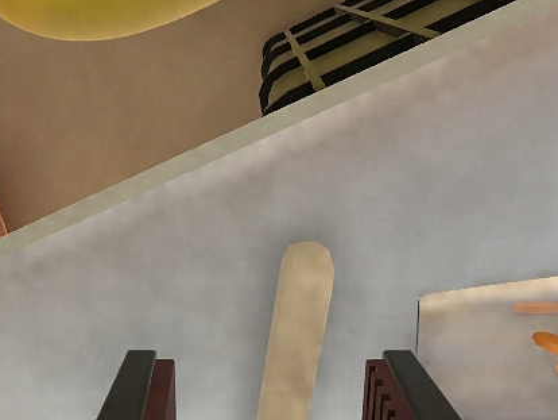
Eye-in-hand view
Query: Tell which is farther away: pixel (11, 295) or pixel (360, 12).
A: pixel (11, 295)
B: pixel (360, 12)
Result: B
Query: Judging by depth only, is pixel (527, 106) nearer to the viewer than pixel (410, 3)?
A: No
B: Yes
Result: B
Query: Tell me how far into the scene the pale beige utensil at (312, 300) sits, measured from the camera.
A: 0.9 inches
B: 1.9 inches
C: 4.2 inches
Result: C
Query: How far away from the viewer does pixel (262, 299) sit?
A: 8.9 inches
B: 17.1 inches
C: 4.7 inches
Result: C
